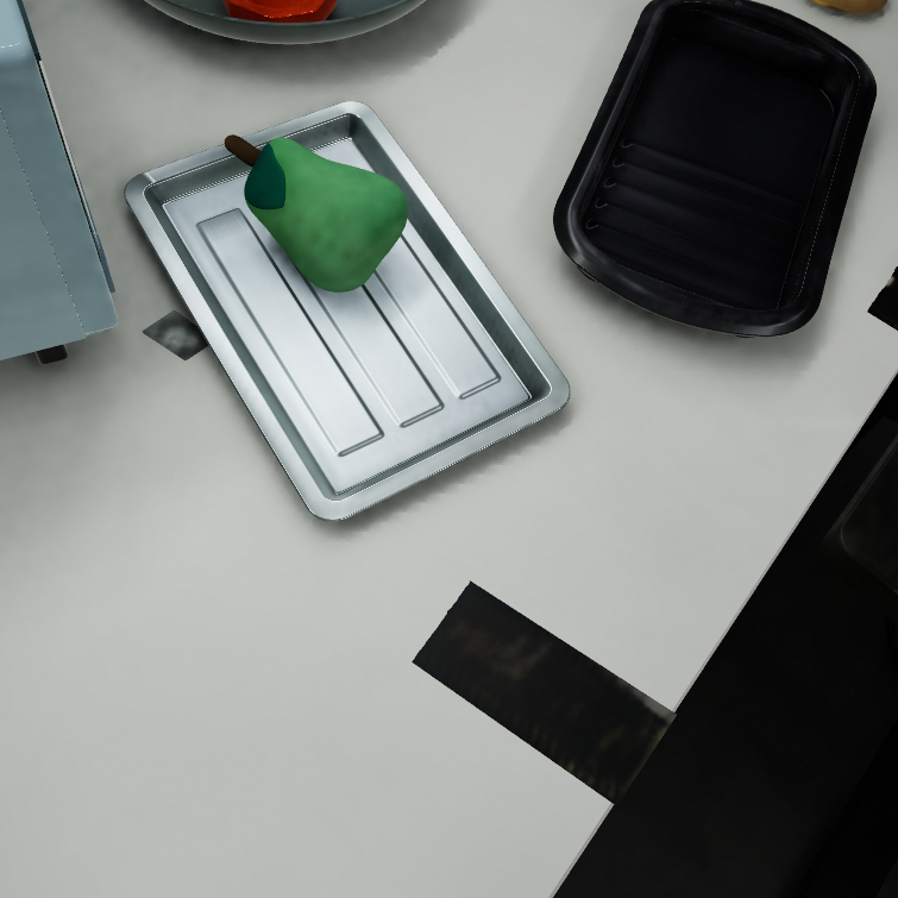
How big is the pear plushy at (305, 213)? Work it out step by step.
True size ≈ 8.1 cm
Opposite edges: (243, 189), (392, 248)
Size in the image = √((392 − 243)² + (248 − 189)²) = 160 px
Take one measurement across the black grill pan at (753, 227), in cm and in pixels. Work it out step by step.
True size ≈ 15.3 cm
Opposite edges: (593, 120), (845, 204)
Size in the image = √((845 − 593)² + (204 − 120)²) = 266 px
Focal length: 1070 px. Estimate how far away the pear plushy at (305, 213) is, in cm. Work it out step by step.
Distance = focal length × true size ÷ size in the image = 1070 × 8.1 ÷ 160 = 54.2 cm
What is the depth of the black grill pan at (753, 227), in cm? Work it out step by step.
Distance = focal length × true size ÷ size in the image = 1070 × 15.3 ÷ 266 = 61.5 cm
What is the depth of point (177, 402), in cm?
53.6
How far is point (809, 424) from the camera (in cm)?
58.5
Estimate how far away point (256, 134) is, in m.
0.604
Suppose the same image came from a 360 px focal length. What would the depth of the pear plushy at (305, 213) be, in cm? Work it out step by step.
Distance = focal length × true size ÷ size in the image = 360 × 8.1 ÷ 160 = 18.2 cm
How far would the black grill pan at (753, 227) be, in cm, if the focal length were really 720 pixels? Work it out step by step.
Distance = focal length × true size ÷ size in the image = 720 × 15.3 ÷ 266 = 41.4 cm
